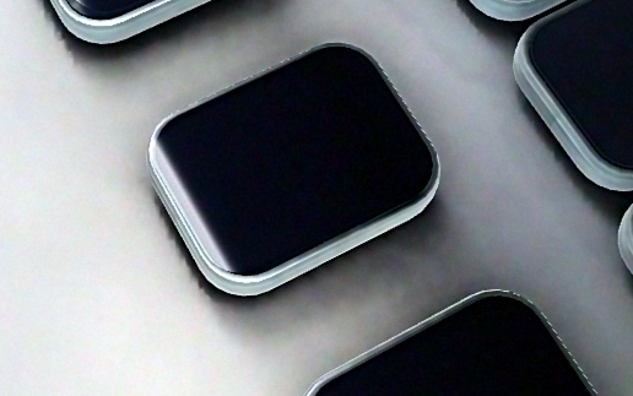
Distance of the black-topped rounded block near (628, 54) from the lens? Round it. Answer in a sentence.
I'd say 0.24m.

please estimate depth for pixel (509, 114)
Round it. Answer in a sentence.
The depth is 0.25m.

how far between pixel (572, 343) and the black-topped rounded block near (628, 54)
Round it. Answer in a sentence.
It's about 0.06m.

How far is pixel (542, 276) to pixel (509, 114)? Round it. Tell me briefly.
Around 0.03m, point to point.

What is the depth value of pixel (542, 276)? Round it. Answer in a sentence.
The camera is 0.24m from pixel (542, 276).

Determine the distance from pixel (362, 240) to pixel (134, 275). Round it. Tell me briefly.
About 0.04m.

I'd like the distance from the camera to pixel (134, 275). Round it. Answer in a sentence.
The camera is 0.23m from pixel (134, 275).

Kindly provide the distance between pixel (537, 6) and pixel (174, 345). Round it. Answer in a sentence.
It's about 0.09m.

